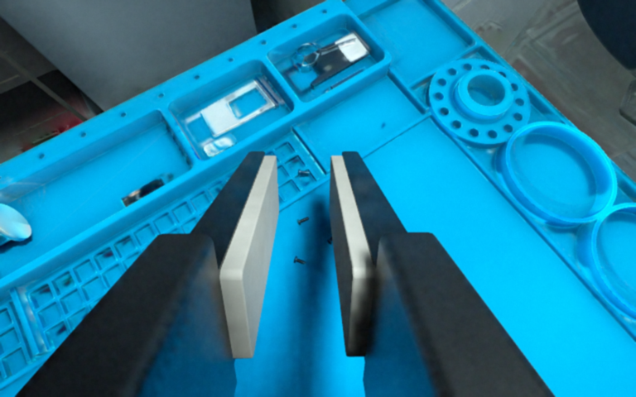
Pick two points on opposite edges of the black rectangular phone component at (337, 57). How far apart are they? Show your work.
Actual size ≈ 2.5 cm
Edge pixels: (313, 72), (361, 44)
Apparent size = √((361 - 313)² + (72 - 44)²) = 56 px
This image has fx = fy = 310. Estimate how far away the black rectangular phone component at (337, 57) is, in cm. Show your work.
Depth = focal length · actual size / apparent size = 310 · 2.5 / 56 = 13.8 cm
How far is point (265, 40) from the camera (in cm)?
12.7
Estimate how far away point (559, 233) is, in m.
0.11
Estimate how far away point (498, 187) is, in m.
0.12
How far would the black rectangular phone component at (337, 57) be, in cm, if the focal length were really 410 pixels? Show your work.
Depth = focal length · actual size / apparent size = 410 · 2.5 / 56 = 18.3 cm
